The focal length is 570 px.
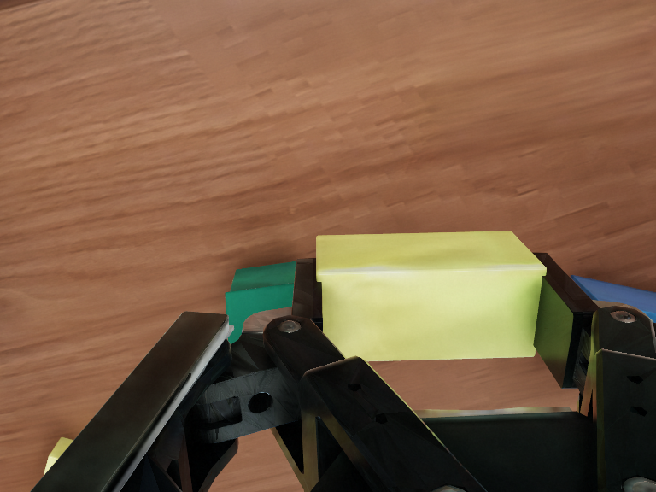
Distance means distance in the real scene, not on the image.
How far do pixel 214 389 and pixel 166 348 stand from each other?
0.54 inches

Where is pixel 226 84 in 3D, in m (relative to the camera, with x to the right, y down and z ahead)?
(-0.041, -0.065, 0.229)

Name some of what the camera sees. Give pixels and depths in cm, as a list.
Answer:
- yellow block (393, 321): 15.4 cm

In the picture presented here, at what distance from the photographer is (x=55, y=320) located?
26.6 cm

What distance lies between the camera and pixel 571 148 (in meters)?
0.24

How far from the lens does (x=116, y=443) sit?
0.278 ft

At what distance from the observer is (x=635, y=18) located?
0.739 ft

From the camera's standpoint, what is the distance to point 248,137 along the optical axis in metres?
0.24

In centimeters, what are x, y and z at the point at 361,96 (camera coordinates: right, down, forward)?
(1.4, -6.1, 23.3)

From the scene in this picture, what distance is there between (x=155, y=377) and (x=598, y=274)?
0.23 m

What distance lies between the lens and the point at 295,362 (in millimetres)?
110

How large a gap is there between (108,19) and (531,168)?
0.18 metres

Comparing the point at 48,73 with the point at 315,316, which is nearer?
the point at 315,316

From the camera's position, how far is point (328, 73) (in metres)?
0.23

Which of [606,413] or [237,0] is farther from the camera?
[237,0]

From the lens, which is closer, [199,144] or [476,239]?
[476,239]

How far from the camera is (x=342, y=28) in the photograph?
0.732ft

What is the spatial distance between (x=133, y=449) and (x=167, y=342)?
0.096 ft
